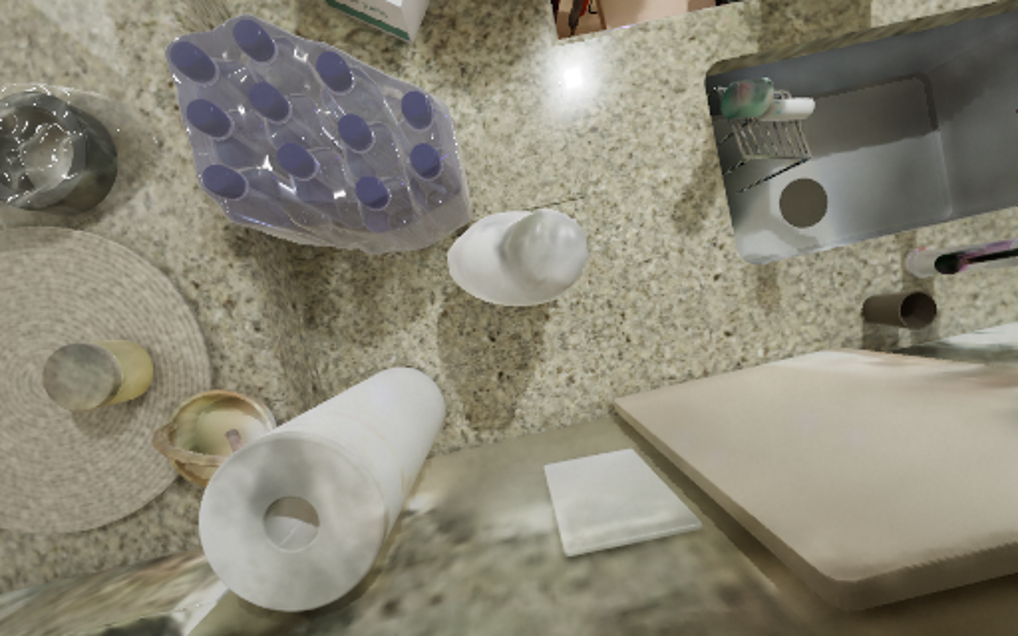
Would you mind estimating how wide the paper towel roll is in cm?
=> I'd put it at 12.7 cm.
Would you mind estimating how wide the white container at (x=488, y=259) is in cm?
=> I'd put it at 10.4 cm.
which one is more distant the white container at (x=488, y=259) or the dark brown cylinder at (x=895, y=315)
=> That would be the dark brown cylinder.
